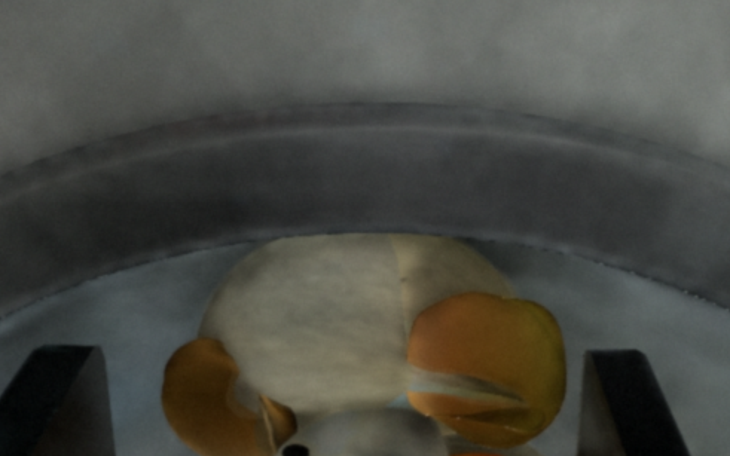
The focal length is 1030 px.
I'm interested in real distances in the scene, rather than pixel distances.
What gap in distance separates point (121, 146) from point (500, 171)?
1.25 inches

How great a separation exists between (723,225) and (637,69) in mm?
15

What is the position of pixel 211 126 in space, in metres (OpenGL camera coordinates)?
(-0.013, 0.008, -0.086)

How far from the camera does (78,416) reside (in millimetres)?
110

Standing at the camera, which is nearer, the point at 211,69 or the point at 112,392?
the point at 211,69

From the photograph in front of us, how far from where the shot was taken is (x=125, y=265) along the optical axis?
0.090 meters

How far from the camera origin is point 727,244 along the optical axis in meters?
0.087

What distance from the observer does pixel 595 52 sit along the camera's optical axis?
0.083 meters

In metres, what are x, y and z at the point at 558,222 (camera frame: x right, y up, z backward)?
(0.016, 0.001, -0.087)

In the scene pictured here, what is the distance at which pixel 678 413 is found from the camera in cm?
14.9

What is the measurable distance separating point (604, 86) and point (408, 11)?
0.057 feet

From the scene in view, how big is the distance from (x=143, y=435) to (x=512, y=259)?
0.064 meters

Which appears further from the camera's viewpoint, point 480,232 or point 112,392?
point 112,392

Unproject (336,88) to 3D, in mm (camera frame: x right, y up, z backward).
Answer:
(-2, 12, -85)

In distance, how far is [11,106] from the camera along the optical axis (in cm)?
8.7

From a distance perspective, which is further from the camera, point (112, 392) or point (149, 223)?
point (112, 392)

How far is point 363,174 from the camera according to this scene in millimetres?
86

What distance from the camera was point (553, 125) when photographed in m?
0.085

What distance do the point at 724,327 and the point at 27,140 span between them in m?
0.083

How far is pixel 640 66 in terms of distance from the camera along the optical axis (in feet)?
0.275
